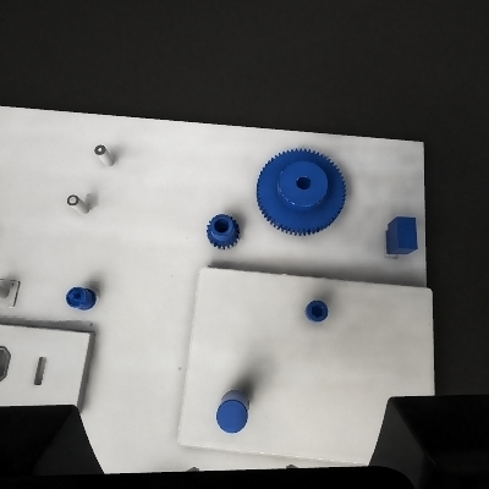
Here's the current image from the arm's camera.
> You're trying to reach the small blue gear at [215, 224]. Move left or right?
Left
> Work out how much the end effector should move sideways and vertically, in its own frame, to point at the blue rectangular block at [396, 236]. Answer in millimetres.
Right: 98 mm, up: 58 mm
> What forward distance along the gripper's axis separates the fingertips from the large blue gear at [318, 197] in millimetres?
Around 137 mm
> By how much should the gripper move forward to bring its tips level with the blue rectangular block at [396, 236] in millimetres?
Around 118 mm
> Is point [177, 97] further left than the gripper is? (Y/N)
Y
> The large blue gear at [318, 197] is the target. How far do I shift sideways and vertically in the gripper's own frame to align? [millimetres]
Right: 51 mm, up: 80 mm
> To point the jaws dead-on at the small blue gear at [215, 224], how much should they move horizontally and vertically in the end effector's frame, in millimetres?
Left: 17 mm, up: 63 mm
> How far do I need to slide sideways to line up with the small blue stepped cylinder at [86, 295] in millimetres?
Left: 98 mm
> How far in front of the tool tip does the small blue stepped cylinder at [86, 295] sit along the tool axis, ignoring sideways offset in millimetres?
Around 111 mm
